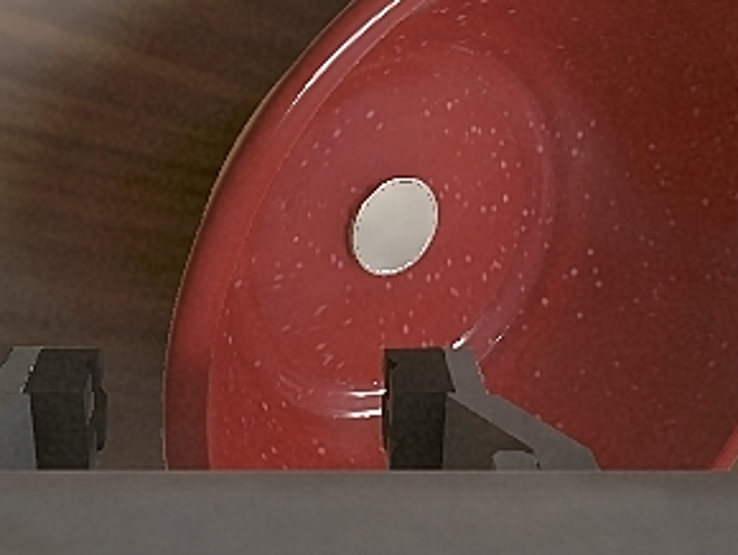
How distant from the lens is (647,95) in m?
0.243

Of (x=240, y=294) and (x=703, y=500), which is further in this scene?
(x=240, y=294)

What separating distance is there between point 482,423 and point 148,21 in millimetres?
100

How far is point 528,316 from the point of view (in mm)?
275

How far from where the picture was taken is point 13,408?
0.500ft

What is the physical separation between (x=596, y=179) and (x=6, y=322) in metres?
0.147

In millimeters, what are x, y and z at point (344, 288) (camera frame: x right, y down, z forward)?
(-6, 2, 242)

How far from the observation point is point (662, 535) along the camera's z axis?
0.385ft

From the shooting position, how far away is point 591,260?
0.890 ft

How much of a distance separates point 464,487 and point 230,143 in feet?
0.364

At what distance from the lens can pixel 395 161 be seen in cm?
23.7

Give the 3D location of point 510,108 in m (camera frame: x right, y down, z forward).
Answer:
(0.034, -0.041, 0.250)

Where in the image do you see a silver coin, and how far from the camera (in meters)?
(398, 207), 0.239 meters

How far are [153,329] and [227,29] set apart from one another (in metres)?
0.066

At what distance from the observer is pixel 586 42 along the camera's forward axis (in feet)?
0.767

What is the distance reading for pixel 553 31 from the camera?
0.232m
